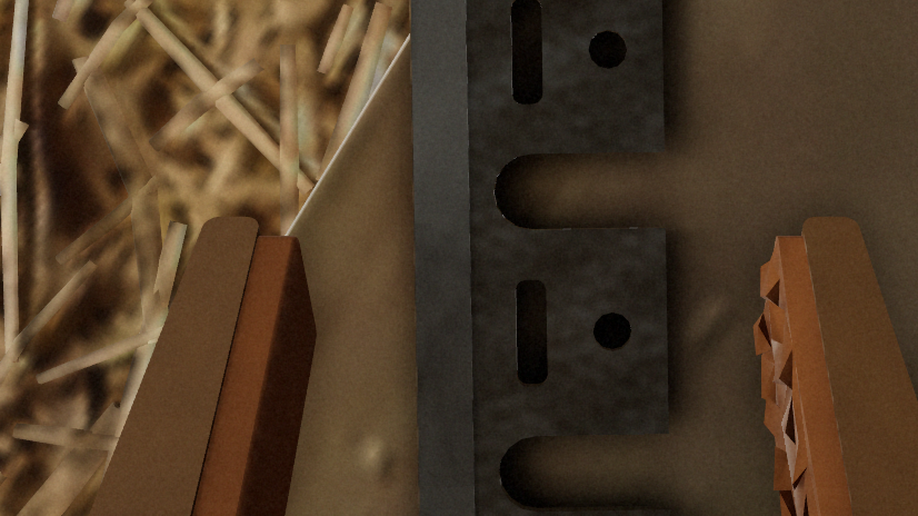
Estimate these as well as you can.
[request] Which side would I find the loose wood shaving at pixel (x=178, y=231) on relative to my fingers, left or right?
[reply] left
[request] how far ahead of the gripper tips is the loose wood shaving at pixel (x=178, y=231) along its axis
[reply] 6.5 centimetres
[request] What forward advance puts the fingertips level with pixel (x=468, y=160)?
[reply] 2.3 centimetres
